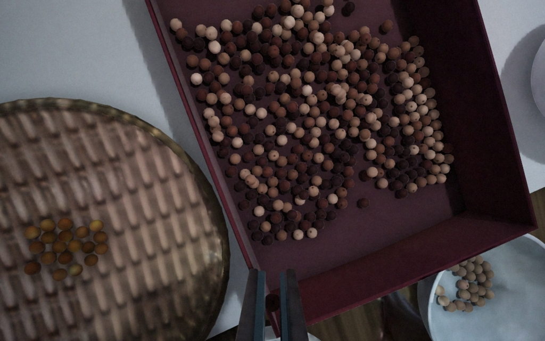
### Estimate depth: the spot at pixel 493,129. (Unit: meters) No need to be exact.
0.19 m

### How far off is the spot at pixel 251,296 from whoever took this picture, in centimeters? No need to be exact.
11 cm

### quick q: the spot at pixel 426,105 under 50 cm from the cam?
Yes

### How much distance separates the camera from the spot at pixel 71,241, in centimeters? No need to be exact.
19 cm

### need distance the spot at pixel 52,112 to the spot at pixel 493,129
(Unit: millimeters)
282 mm

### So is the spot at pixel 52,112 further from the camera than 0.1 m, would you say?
Yes

